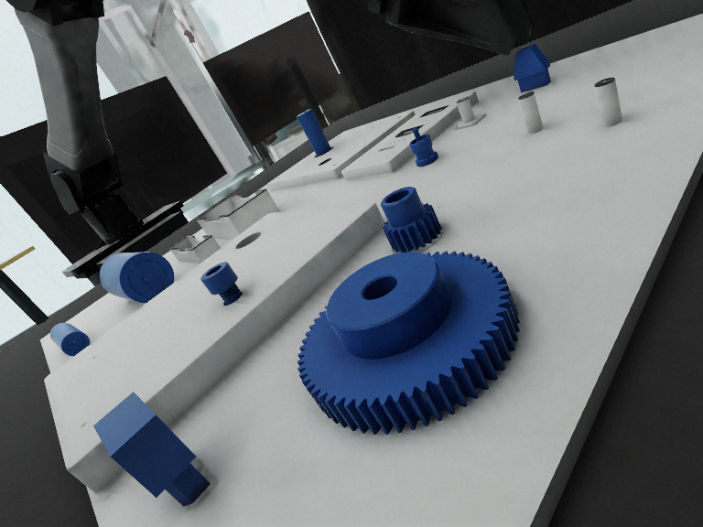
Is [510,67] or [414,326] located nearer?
[414,326]

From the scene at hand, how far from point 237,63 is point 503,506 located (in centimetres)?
182.9

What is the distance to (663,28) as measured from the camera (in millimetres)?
263

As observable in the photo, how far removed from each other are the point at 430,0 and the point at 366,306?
257mm

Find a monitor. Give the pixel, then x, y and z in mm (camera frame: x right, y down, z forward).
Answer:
(278, 94), at (-302, -700, 1711)

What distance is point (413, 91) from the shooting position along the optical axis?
0.586 meters

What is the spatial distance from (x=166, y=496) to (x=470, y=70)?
1.741 ft

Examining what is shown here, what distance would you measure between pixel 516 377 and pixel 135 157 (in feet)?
4.096

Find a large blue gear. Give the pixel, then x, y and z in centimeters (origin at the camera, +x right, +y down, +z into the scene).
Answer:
(451,336), at (2.4, 1.7, 9.9)

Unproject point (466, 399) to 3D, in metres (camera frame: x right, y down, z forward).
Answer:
(0.026, 0.031, 0.094)

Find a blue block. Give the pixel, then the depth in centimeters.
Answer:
(536, 77), 27.7 centimeters

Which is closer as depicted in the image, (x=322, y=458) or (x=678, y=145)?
(x=322, y=458)

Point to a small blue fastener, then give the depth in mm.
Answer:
[218,281], 165 mm

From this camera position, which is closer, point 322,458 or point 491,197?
point 322,458

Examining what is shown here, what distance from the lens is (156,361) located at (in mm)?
156

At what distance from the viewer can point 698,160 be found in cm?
13.0

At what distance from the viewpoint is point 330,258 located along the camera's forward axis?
0.586 ft

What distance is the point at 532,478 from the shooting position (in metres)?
0.074

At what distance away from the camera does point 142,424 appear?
0.096m

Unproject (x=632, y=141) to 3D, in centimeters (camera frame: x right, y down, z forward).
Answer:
(10.8, -4.7, 15.9)

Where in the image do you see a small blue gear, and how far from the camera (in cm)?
[416,230], 16.1 cm

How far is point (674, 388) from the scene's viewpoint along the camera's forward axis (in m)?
0.082

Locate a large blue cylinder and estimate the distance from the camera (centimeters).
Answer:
(117, 270), 26.1 centimeters
